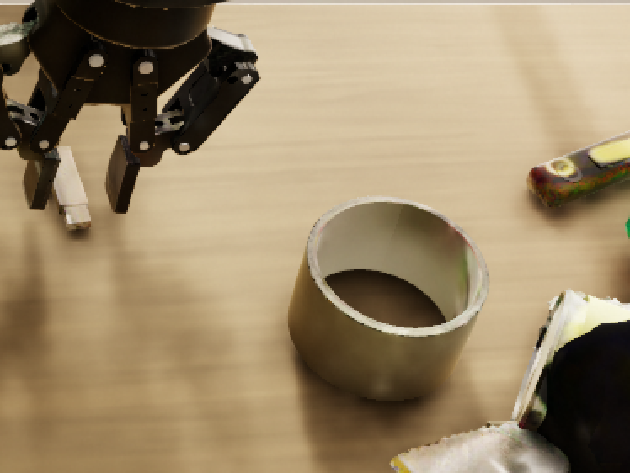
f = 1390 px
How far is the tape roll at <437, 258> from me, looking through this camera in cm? ~67.9 cm
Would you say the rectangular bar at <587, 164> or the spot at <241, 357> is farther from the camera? The rectangular bar at <587, 164>
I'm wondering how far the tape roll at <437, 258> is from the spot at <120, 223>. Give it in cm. ~15.8 cm
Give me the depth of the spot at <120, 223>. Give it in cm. ~69.1 cm
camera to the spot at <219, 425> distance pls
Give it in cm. ~62.0 cm
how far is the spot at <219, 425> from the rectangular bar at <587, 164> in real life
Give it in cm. ~27.0 cm
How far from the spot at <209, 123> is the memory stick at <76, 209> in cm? ~8.5 cm
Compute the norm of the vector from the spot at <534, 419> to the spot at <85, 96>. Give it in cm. ~24.4 cm
